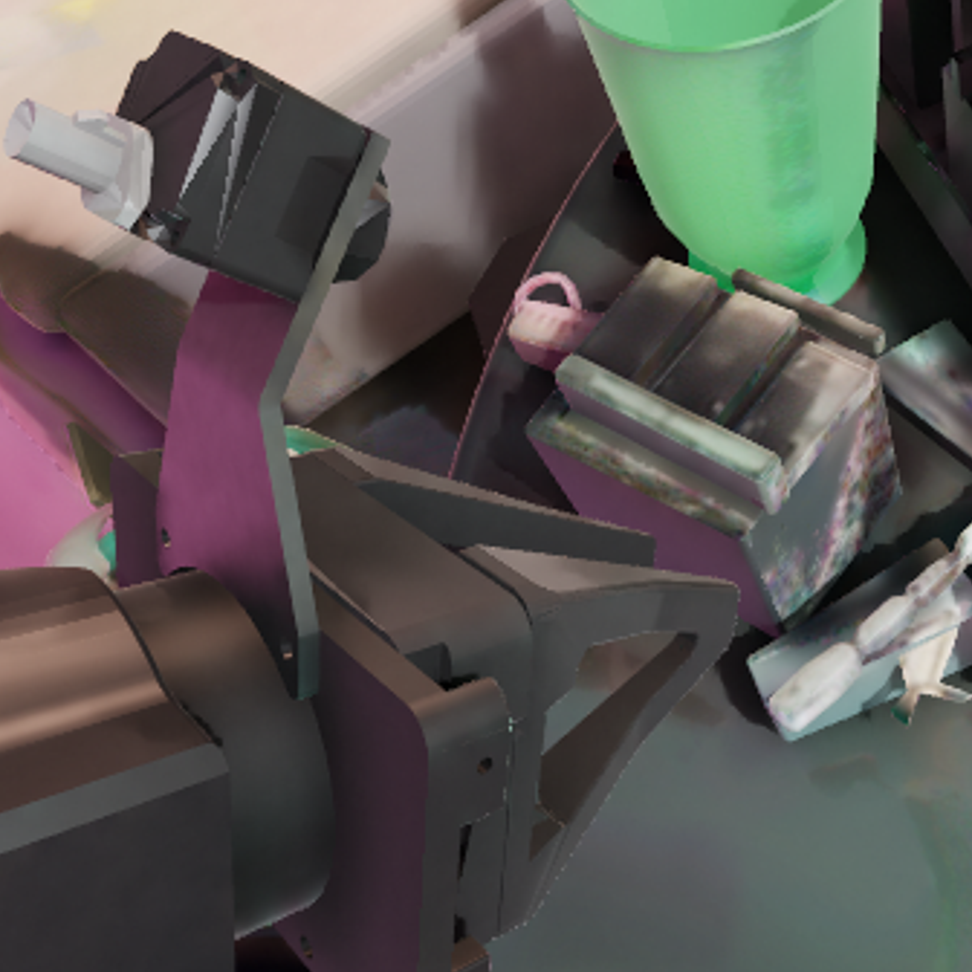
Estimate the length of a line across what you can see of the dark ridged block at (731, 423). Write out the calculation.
Physical size ≈ 10.0 cm
Opposite edges: (596, 325), (875, 527)
Apparent size = √((875 − 596)² + (527 − 325)²) = 344 px
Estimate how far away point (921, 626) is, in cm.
31.1
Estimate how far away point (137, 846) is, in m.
0.145
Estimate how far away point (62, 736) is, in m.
0.148
